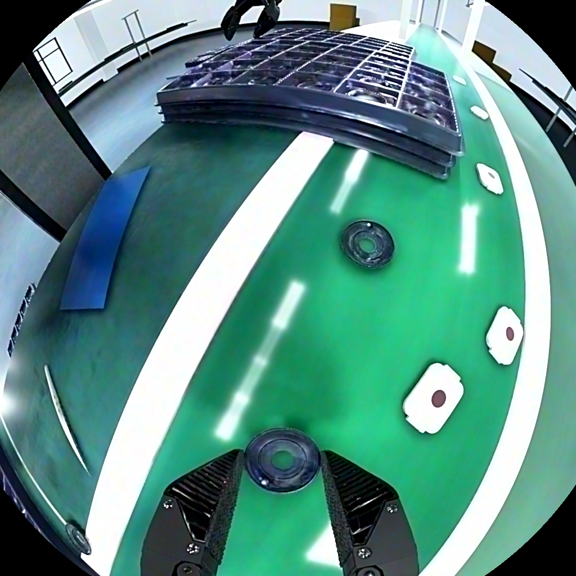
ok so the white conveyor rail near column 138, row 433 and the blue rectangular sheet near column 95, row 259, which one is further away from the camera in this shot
the blue rectangular sheet
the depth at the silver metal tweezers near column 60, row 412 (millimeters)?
138 mm
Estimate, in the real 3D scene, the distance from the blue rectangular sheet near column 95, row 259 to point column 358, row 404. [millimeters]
282 mm
